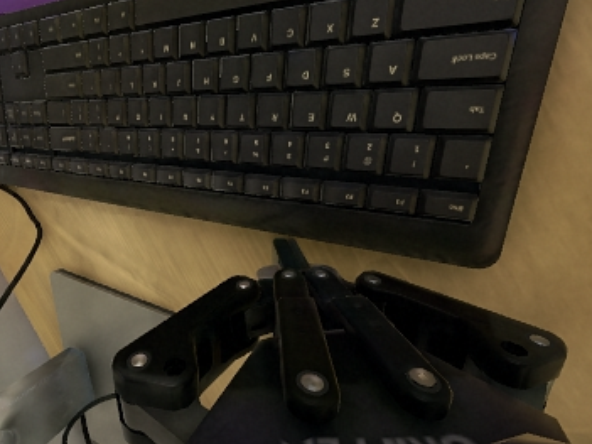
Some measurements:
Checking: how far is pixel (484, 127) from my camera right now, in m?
Approximately 0.142 metres.
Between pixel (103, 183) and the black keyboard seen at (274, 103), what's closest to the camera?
The black keyboard seen at (274, 103).
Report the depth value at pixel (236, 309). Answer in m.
Approximately 0.109 metres.
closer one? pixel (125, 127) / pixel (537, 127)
Pixel (537, 127).
